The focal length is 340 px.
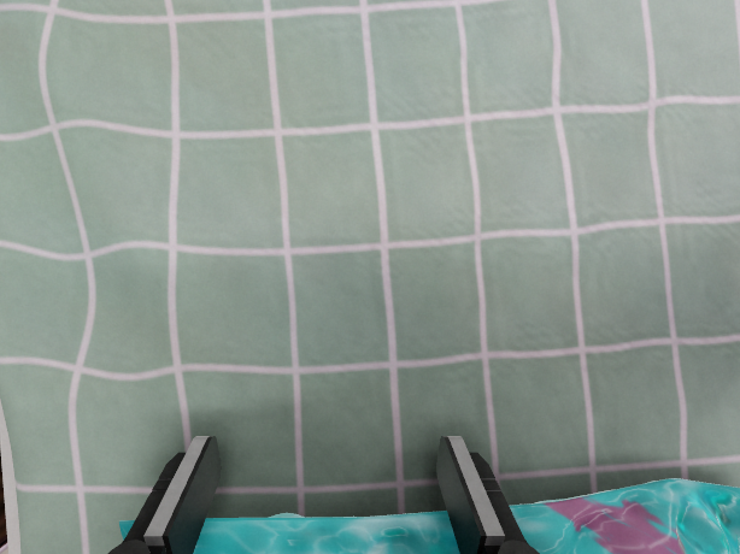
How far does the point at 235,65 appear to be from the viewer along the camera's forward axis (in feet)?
0.449

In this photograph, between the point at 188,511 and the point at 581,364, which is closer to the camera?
the point at 188,511

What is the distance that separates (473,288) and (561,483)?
0.290ft

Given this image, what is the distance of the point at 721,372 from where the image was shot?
0.507 feet

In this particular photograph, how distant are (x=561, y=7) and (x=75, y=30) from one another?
0.205 meters

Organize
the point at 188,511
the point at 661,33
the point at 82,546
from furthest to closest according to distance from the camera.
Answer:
the point at 661,33
the point at 82,546
the point at 188,511

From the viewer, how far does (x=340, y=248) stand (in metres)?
0.139

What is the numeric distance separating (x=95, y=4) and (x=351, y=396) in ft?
0.644

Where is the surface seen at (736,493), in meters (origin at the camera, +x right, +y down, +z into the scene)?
(0.139, 0.083, 0.141)

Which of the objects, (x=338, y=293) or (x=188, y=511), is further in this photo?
(x=338, y=293)

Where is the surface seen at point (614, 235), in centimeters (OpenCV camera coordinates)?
(10.1, -1.7, 15.2)

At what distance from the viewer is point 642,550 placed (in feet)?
0.395

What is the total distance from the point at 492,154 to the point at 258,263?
108 millimetres

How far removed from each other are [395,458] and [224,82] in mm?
172

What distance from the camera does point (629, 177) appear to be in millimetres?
153

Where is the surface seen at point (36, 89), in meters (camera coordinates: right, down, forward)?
(-0.140, -0.078, 0.128)

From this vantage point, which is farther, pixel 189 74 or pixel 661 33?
pixel 661 33

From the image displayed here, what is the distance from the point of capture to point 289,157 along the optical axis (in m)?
0.138

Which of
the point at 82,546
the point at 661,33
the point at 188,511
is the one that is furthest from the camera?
the point at 661,33

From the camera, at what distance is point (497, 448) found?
0.144 meters

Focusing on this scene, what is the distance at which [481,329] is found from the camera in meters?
0.144

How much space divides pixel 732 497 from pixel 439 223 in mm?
152

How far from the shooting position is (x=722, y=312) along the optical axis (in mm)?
155
